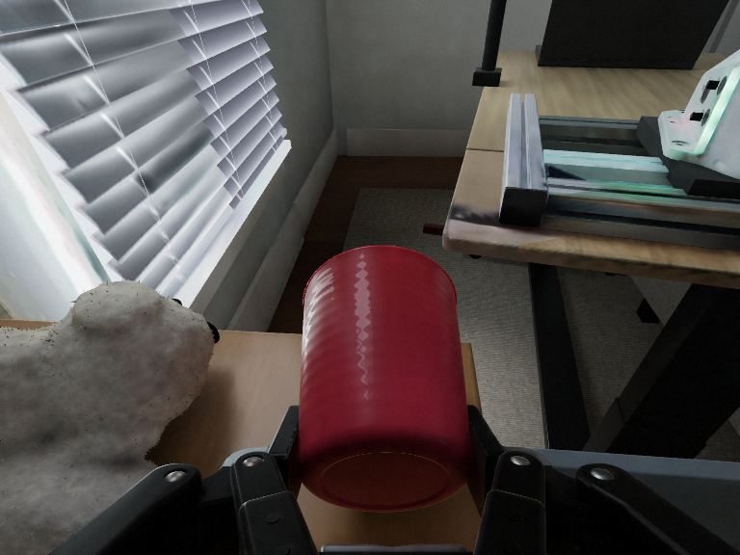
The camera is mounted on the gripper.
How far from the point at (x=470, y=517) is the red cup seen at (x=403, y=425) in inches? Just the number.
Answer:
3.3
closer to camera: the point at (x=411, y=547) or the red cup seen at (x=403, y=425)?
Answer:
point at (x=411, y=547)
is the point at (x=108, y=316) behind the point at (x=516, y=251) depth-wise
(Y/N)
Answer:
N
